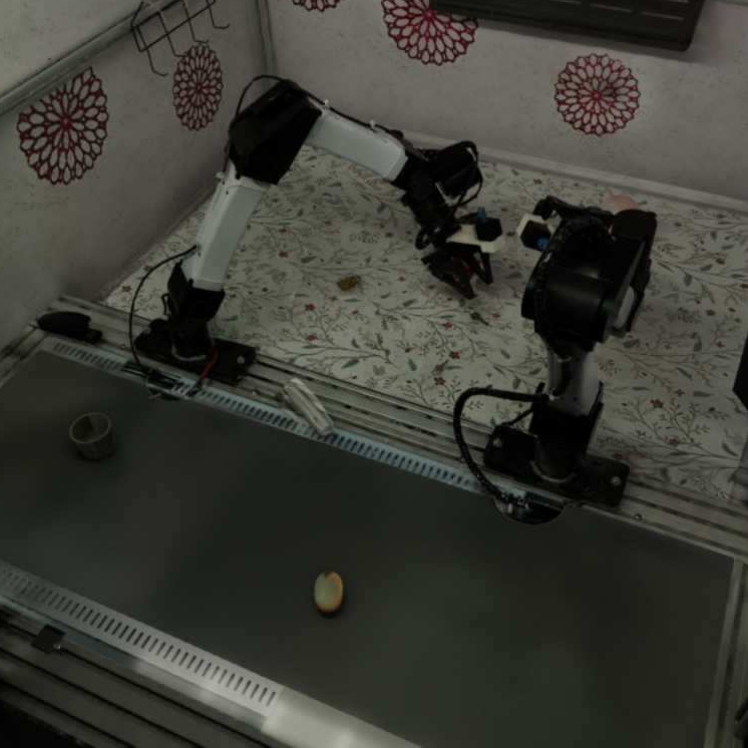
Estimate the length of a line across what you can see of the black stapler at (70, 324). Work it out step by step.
True size: about 11.5 cm
Edge pixels: (41, 316), (103, 333)
Size in pixels = sqrt((103 - 41)^2 + (333 - 316)^2) = 64 px
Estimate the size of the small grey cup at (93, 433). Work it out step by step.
True size: about 6.7 cm
Edge pixels: (82, 416), (107, 454)
Size in pixels = sqrt((107 - 82)^2 + (454 - 416)^2) = 45 px
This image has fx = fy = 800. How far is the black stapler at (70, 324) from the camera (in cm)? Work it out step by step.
Depth = focal length * true size / size in pixels = 800 * 11.5 / 64 = 143.8 cm
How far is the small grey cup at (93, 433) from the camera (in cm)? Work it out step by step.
Depth = focal length * true size / size in pixels = 800 * 6.7 / 45 = 119.1 cm
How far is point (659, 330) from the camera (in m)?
1.363
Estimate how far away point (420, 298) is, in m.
1.429
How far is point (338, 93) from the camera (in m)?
1.832
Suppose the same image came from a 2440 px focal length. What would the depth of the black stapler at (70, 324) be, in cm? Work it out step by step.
Depth = focal length * true size / size in pixels = 2440 * 11.5 / 64 = 438.4 cm
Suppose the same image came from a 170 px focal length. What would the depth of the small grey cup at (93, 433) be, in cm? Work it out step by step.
Depth = focal length * true size / size in pixels = 170 * 6.7 / 45 = 25.3 cm
